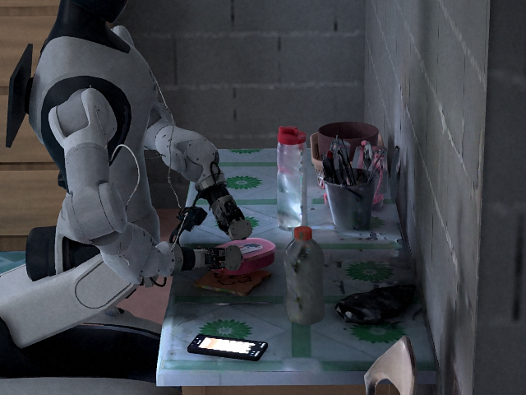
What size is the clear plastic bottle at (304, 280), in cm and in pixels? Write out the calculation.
True span ~ 19.1 cm
Endpoints: (304, 241), (304, 325)
Apparent span = 325 - 241 = 84 px
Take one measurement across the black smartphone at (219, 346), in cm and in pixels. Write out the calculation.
True span ~ 16.4 cm
Endpoints: (190, 343), (264, 352)
Apparent span = sqrt((264 - 190)**2 + (352 - 343)**2) = 75 px
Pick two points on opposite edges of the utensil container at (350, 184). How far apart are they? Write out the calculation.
True span ~ 13.3 cm
Endpoints: (324, 181), (374, 187)
Apparent span = sqrt((374 - 324)**2 + (187 - 181)**2) = 50 px
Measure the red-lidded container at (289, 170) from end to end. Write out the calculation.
True span ~ 23.5 cm
Endpoints: (291, 144), (291, 231)
Apparent span = 231 - 144 = 87 px
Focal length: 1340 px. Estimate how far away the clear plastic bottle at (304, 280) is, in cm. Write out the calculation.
Depth = focal length * true span / apparent span = 1340 * 19.1 / 84 = 304.7 cm
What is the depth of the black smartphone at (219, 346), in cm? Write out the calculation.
Depth = focal length * true span / apparent span = 1340 * 16.4 / 75 = 293.0 cm
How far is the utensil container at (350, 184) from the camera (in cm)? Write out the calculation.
Depth = focal length * true span / apparent span = 1340 * 13.3 / 50 = 356.4 cm
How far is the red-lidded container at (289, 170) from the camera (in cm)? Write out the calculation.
Depth = focal length * true span / apparent span = 1340 * 23.5 / 87 = 362.0 cm
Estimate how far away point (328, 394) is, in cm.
285.2
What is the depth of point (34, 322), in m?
3.308
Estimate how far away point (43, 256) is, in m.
3.305
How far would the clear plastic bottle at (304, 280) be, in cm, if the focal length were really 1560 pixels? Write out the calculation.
Depth = focal length * true span / apparent span = 1560 * 19.1 / 84 = 354.7 cm
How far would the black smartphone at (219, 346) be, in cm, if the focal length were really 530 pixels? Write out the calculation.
Depth = focal length * true span / apparent span = 530 * 16.4 / 75 = 115.9 cm
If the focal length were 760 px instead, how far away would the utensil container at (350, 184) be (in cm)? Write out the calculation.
Depth = focal length * true span / apparent span = 760 * 13.3 / 50 = 202.2 cm
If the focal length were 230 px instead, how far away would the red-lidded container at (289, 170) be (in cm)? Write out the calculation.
Depth = focal length * true span / apparent span = 230 * 23.5 / 87 = 62.1 cm
